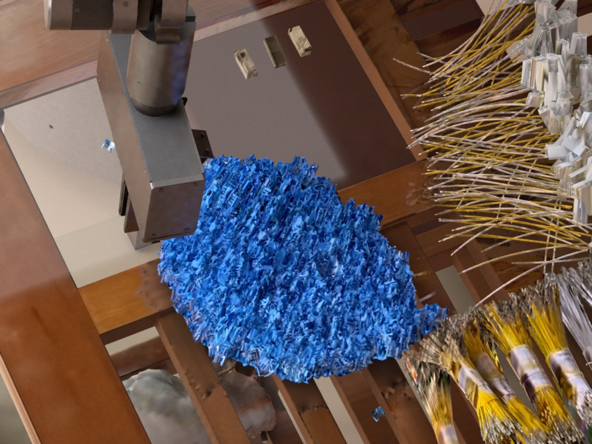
> Could you tell me how far apart the loose off-white housing at (x=241, y=58) and pixel (x=137, y=142) really are in m?
0.32 metres
> Between pixel (x=241, y=228) and pixel (x=352, y=244), what's the distance in m?
0.10 metres
> Hey, which is nearer the camera, pixel (x=137, y=142) or pixel (x=547, y=178)?
pixel (x=137, y=142)
> Next, the distance between pixel (x=547, y=178) and pixel (x=148, y=192). (Unit: m)
0.45 metres
> The loose off-white housing at (x=241, y=58) — depth in m?
2.10 metres
> how about pixel (x=241, y=228), is it farther than 4.8 metres from the camera
Return a boolean.
false
